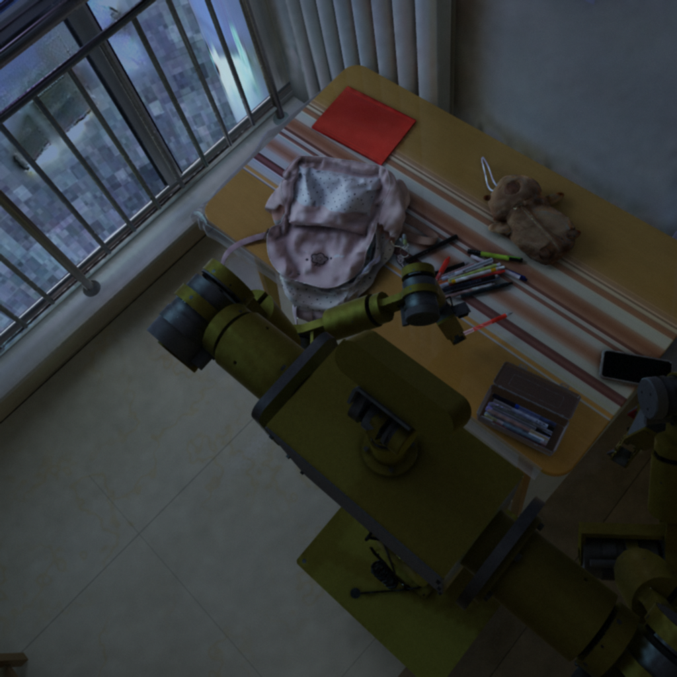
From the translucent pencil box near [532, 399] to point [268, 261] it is 0.8 m.
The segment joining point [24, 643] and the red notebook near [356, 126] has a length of 2.0 m.
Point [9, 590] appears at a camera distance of 2.3 m.
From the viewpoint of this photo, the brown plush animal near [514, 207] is 1.7 m away.
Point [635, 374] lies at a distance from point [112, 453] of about 1.8 m.
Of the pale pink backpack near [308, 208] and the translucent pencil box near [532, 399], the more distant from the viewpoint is the pale pink backpack.
